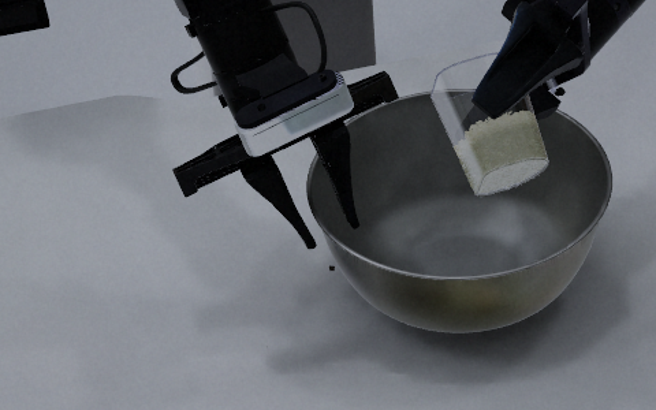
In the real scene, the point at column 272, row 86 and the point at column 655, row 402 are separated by 1 ft, point to point.
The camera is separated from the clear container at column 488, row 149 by 5 ft.
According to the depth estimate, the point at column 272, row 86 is 5 ft from the camera.
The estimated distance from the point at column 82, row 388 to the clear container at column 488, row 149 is 1 ft.
